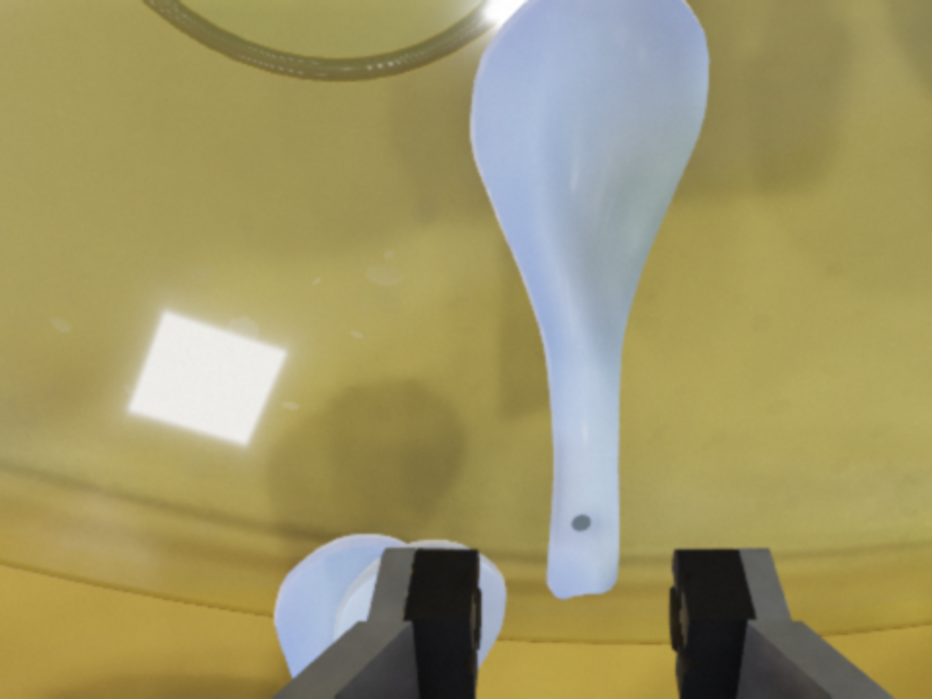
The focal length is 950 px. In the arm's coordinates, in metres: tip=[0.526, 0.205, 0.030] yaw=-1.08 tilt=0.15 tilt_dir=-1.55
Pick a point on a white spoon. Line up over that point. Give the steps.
White spoon: pixel (635, 99)
Where the gripper would land: (525, 340)
Error right in the image ≈ 0.022 m
Error up in the image ≈ 0.055 m
Image right, in the arm's axes = (cos(yaw), sin(yaw)) = (cos(-1.08), sin(-1.08)) = (0.471, -0.882)
Image up, in the arm's axes = (-sin(yaw), cos(yaw)) = (0.882, 0.471)
Move = error right × image right + error up × image up = 0.022 × (0.471, -0.882) + 0.055 × (0.882, 0.471) = (0.059, 0.007) m
Goal = tip + move = (0.526, 0.205) + (0.059, 0.007) = (0.585, 0.212) m
Distance to move = √(0.059² + 0.007²) = 0.059 m
Already lined up (within 0.02 m)? 0.059 ≥ 0.02, so no
